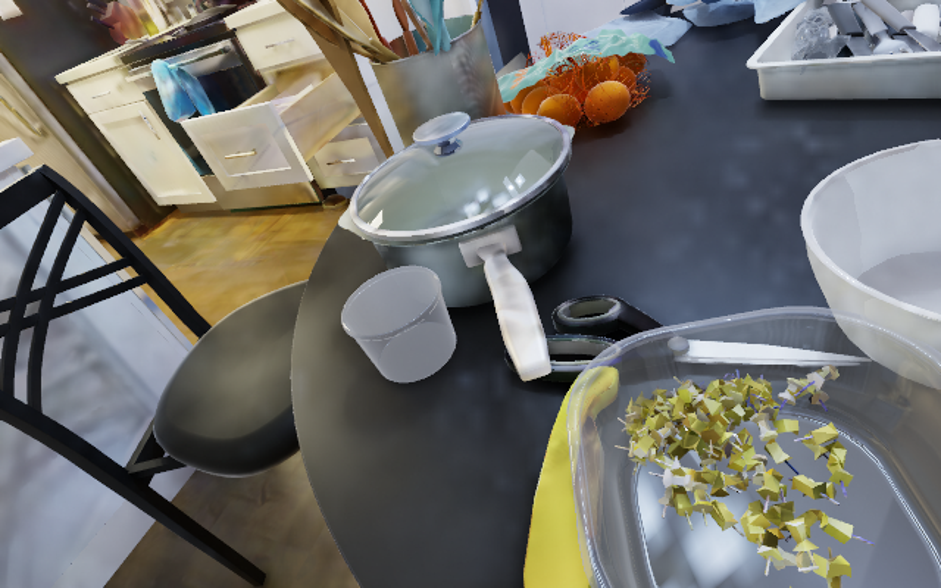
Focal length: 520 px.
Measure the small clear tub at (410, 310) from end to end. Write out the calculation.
True size ≈ 9.0 cm
Endpoints: (381, 273), (417, 380)
Size in pixels = √((417 − 381)² + (380 − 273)²) = 113 px
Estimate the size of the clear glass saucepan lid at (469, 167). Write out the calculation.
True size ≈ 20.0 cm
Endpoints: (350, 207), (568, 134)
Size in pixels = √((568 − 350)² + (207 − 134)²) = 230 px
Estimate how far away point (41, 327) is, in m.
0.90
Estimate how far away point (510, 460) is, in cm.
32.0
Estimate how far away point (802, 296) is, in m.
0.35
